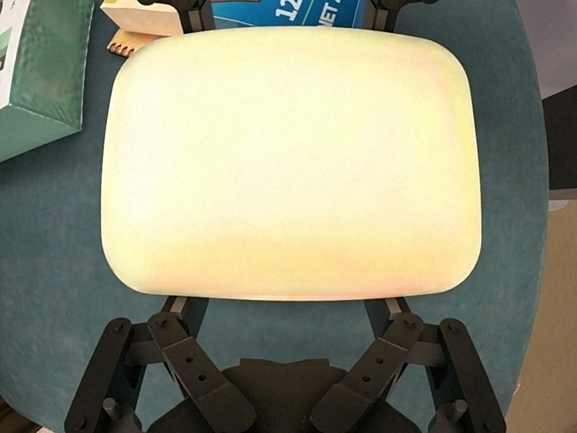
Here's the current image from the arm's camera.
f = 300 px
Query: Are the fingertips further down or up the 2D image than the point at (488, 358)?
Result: up
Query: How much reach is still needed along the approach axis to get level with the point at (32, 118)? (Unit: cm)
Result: 5.4
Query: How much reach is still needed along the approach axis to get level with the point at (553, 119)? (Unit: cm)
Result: 19.3
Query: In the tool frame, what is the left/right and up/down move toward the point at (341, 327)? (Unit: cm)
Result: right by 4.6 / down by 8.3
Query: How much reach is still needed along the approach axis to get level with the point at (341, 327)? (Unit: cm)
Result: 4.7
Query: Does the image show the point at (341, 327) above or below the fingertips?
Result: below
